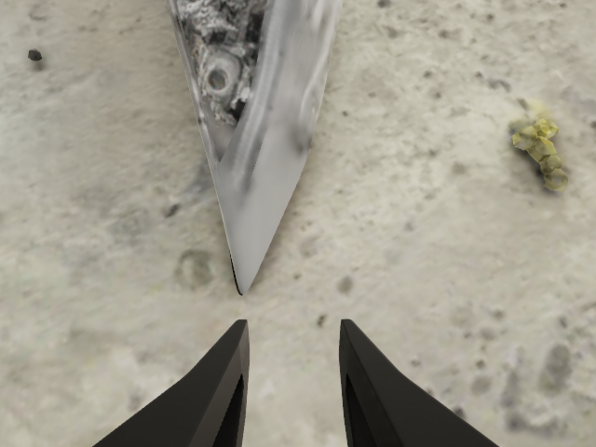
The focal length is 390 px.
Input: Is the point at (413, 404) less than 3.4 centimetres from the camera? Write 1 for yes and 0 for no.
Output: 0
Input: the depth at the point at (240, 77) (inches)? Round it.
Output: roughly 8 inches
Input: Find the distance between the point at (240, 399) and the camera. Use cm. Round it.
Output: roughly 10 centimetres
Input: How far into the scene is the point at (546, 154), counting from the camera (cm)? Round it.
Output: roughly 25 centimetres
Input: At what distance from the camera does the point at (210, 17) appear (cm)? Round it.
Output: roughly 20 centimetres
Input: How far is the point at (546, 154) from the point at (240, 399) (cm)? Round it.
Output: roughly 24 centimetres
